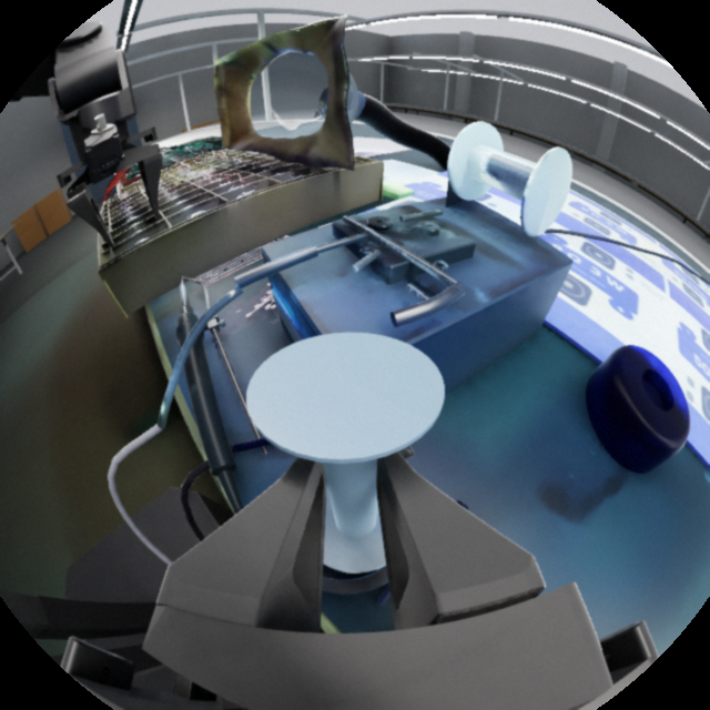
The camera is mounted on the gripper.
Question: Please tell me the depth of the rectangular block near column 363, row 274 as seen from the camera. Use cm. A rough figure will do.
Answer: 15cm

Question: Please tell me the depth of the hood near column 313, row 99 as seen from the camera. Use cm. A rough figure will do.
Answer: 36cm

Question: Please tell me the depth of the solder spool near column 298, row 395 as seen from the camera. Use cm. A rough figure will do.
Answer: 8cm

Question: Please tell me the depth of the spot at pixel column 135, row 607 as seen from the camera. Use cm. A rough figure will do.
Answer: 32cm

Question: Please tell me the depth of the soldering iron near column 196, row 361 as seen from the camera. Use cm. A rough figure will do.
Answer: 19cm

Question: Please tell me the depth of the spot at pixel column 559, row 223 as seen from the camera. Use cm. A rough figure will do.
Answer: 39cm

